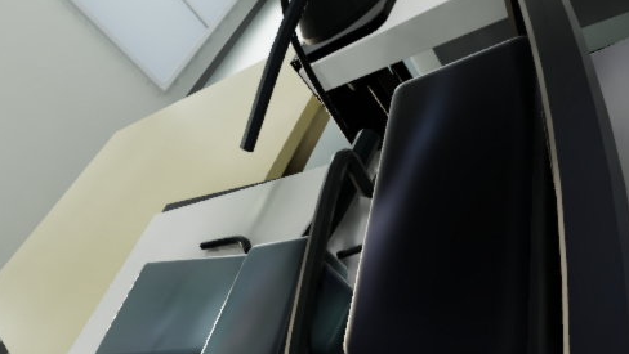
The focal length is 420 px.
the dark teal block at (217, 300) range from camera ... 18 centimetres.
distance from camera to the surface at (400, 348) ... 7 centimetres.
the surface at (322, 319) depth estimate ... 13 centimetres.
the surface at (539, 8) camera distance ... 8 centimetres.
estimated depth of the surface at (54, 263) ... 56 centimetres.
